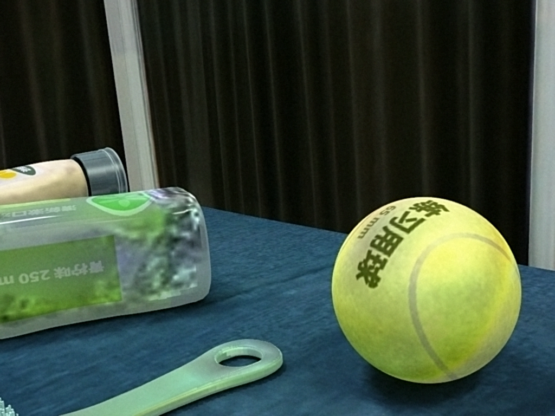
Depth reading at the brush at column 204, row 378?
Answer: 9.2 inches
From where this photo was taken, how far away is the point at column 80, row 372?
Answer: 10.2 inches
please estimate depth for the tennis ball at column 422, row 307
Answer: 7.9 inches
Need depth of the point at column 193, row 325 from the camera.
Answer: 11.8 inches
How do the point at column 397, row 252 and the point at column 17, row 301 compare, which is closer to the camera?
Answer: The point at column 397, row 252
